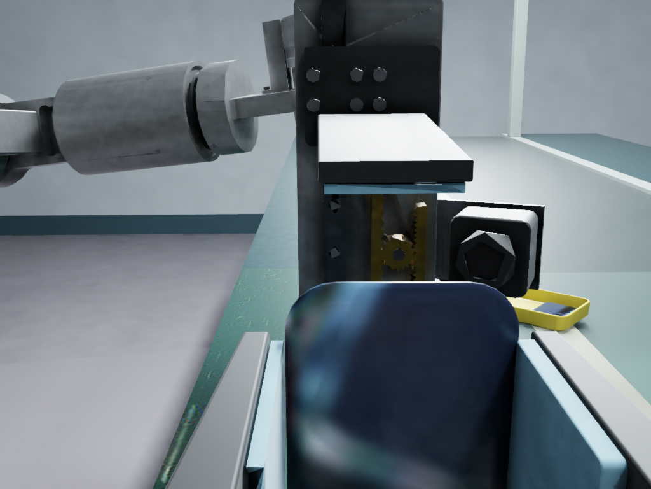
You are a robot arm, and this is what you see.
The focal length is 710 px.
range to the spot at pixel <4, 486>:
174.3 centimetres
range to the spot at pixel <558, 202>:
137.0 centimetres
range to the spot at pixel <466, 252>:
21.2 centimetres
range to the spot at pixel <513, 332>:
11.5 centimetres
range to the spot at pixel <504, 366>:
11.6 centimetres
range to the spot at pixel <427, 454>:
12.0 centimetres
the spot at pixel <493, 228> distance from lens:
21.2 centimetres
the spot at pixel <427, 454> ↔ the spot at pixel <513, 332> distance:
2.5 centimetres
